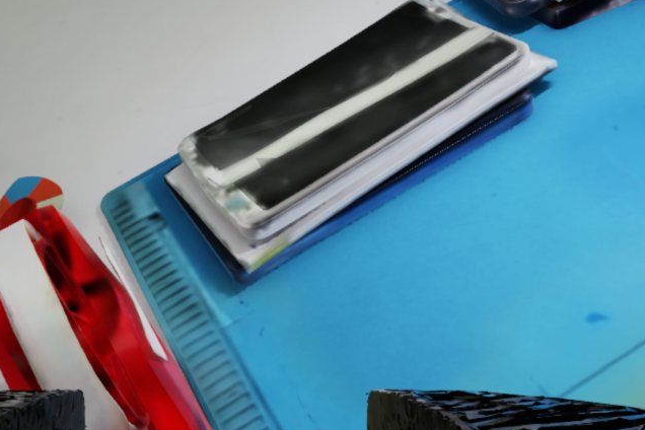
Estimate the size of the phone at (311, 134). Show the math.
Real span ~ 15.7 cm
Endpoints: (208, 198), (486, 27)
Span in pixels = sqrt((486 - 208)**2 + (198 - 27)**2) = 326 px
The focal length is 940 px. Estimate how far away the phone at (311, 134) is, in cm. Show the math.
Depth = focal length * real span / span in pixels = 940 * 15.7 / 326 = 45.3 cm
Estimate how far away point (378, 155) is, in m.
0.419
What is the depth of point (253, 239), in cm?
41.9
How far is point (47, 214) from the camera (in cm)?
35.4
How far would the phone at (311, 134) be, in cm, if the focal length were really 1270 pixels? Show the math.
Depth = focal length * real span / span in pixels = 1270 * 15.7 / 326 = 61.2 cm
